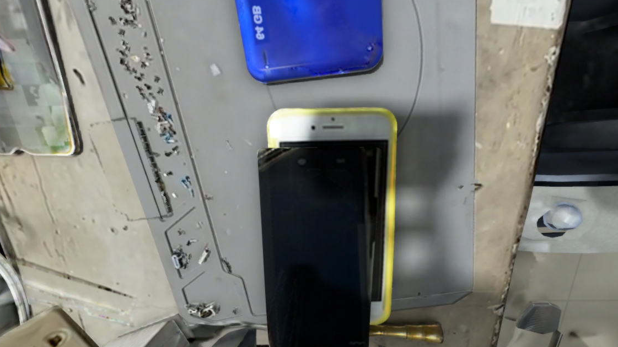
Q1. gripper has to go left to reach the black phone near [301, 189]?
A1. Yes.

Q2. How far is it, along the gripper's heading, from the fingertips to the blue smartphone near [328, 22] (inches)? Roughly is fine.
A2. 2 in from the fingertips.

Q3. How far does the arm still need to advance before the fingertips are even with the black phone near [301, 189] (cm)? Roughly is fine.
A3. 4 cm more.

